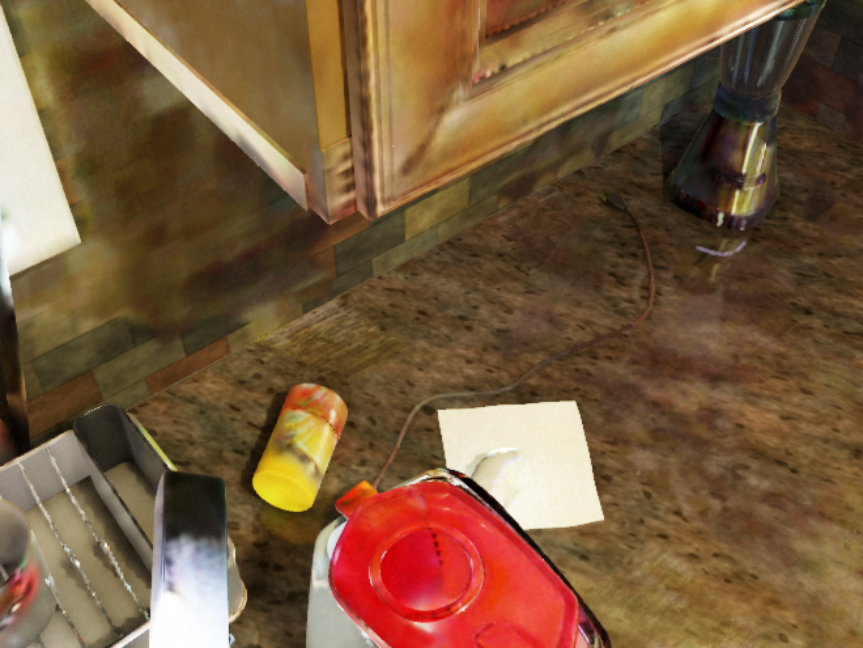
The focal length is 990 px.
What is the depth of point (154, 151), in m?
0.912
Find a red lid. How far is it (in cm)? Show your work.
Position in the image: (436, 605)
Edges: (329, 583), (567, 587)
Apparent span = √((567 − 329)² + (587 − 583)²) = 238 px
Actual span ≈ 17.2 cm
Distance from the camera = focal length × actual span ÷ apparent span = 990 × 17.2 ÷ 238 = 71.5 cm
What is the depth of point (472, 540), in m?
0.752
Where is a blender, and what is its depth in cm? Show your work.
Position in the image: (739, 144)
Edges: (705, 219), (771, 95)
Apparent span = √((771 − 705)² + (219 − 95)²) = 140 px
Actual span ≈ 17.2 cm
Distance from the camera = focal length × actual span ÷ apparent span = 990 × 17.2 ÷ 140 = 121.6 cm
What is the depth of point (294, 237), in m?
1.093
